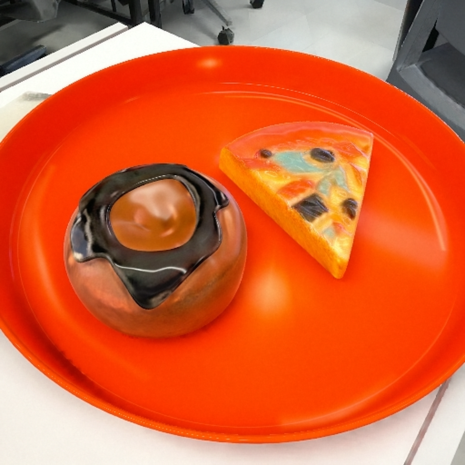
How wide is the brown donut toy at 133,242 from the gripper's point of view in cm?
5 cm
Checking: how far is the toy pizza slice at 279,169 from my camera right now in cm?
16 cm
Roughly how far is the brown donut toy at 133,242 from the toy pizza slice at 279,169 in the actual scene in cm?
6 cm
